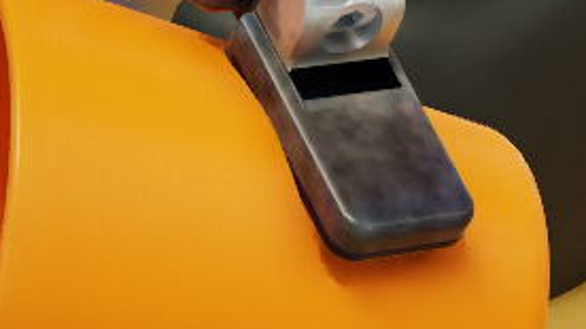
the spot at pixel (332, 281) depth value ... 547 millimeters.
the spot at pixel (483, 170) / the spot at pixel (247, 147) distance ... 39 millimeters.
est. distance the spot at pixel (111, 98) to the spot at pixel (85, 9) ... 19 millimeters.
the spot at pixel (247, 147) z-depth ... 546 millimeters.
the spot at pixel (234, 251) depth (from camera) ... 540 millimeters.
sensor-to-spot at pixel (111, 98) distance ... 539 millimeters.
